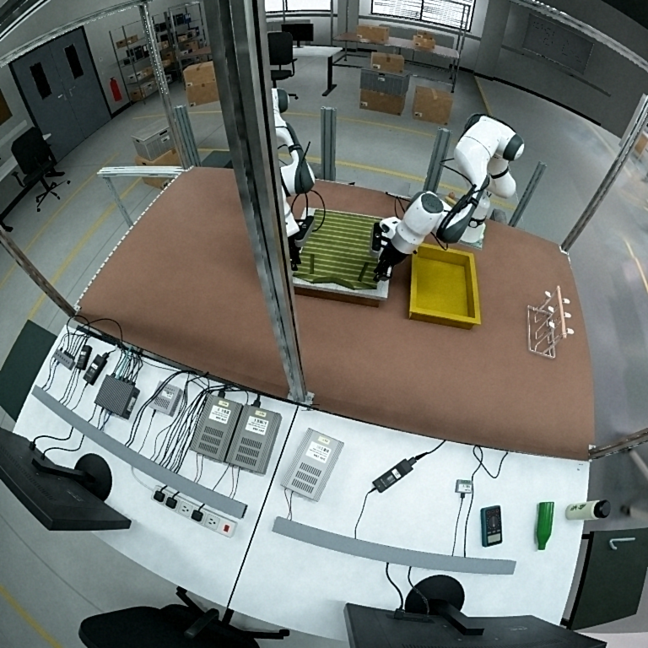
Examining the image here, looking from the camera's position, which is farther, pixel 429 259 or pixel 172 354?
pixel 429 259

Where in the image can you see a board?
(373,294)

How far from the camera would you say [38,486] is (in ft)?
1.659

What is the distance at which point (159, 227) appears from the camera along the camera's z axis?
4.873 ft

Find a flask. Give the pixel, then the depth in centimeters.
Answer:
(601, 510), 62.2 centimeters

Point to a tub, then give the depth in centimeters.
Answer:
(443, 293), 125.9 centimeters

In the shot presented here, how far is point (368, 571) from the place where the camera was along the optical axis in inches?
29.95

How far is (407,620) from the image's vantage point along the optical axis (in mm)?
529

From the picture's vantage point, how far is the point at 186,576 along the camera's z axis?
0.729 m

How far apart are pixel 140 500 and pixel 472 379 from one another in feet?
4.116

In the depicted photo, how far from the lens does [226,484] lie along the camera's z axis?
0.901m

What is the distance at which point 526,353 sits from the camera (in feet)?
3.671

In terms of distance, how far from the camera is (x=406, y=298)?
1249 mm

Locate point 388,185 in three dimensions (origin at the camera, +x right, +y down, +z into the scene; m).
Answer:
(0.498, -1.071, 2.280)

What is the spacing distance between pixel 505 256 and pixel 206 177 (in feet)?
5.677

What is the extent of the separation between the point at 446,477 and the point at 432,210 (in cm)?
81.4

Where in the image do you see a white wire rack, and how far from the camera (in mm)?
[531,351], 1114 mm

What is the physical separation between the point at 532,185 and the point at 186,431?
2.050 metres

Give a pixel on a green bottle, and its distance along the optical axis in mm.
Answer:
[544,524], 744 mm

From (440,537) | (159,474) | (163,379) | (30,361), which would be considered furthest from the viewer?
(30,361)

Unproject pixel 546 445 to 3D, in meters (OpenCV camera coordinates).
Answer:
(0.823, 0.451, 0.926)
